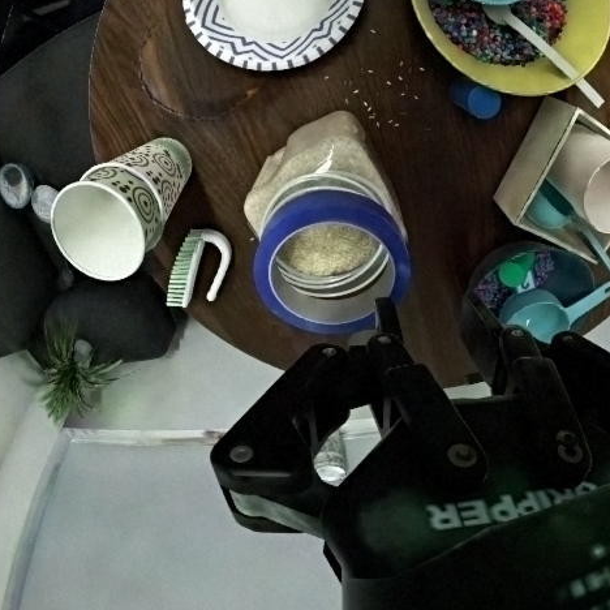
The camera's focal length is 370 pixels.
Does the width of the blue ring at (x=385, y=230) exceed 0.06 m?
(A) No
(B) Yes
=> B
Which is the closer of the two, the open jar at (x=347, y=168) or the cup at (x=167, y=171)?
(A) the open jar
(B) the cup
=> A
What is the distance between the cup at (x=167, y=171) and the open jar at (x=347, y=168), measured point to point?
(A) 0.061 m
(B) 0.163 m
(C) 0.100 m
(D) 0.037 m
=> B
